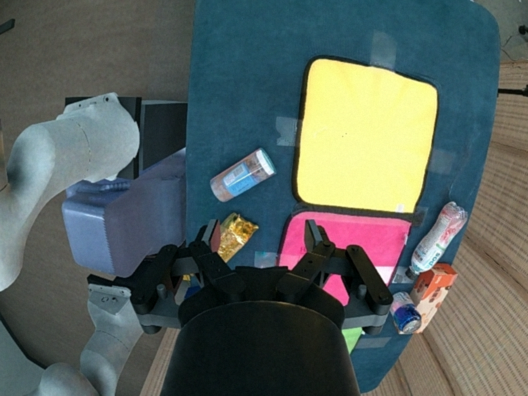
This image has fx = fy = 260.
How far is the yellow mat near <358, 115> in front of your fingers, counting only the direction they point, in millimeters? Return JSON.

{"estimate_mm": 277}

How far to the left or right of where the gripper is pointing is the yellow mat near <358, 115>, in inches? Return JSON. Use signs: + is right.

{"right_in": 7.0}

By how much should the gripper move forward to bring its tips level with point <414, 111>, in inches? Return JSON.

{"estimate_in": 10.7}

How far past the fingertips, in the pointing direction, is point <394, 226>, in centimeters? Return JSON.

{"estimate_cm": 27.0}

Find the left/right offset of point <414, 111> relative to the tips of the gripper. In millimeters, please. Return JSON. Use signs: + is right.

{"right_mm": 301}

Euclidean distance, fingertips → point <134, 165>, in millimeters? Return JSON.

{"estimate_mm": 386}

